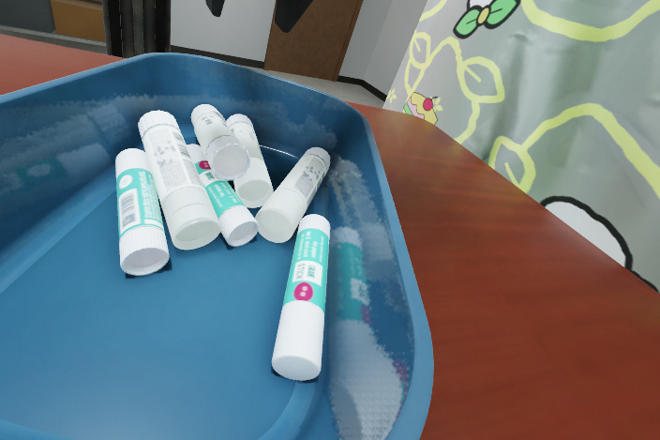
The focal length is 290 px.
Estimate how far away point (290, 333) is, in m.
0.109
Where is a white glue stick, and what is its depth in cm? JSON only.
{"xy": [168, 140], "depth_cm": 17.0}
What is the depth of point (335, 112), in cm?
23.3
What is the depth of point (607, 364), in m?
0.166
